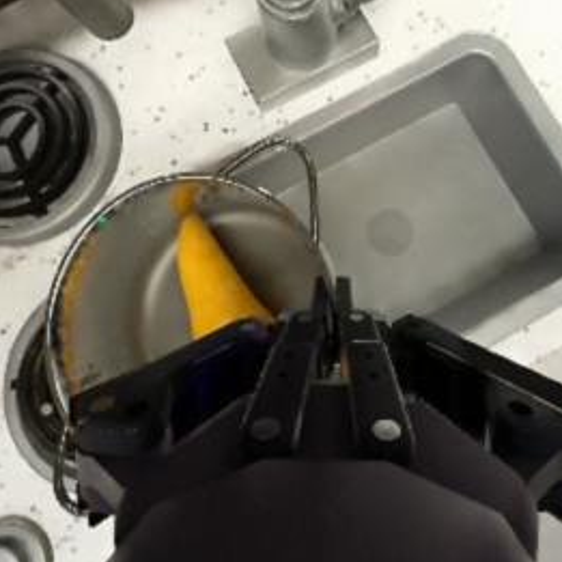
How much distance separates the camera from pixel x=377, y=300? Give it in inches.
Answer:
roughly 13.1 in
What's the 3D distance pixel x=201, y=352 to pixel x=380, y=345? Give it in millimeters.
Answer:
roughly 53 mm
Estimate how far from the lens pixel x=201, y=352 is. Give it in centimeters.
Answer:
roughly 13.6 cm
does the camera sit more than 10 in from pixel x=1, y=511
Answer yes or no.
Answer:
yes
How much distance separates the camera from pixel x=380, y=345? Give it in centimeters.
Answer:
roughly 12.4 cm
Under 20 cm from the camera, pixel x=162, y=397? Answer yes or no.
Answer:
yes
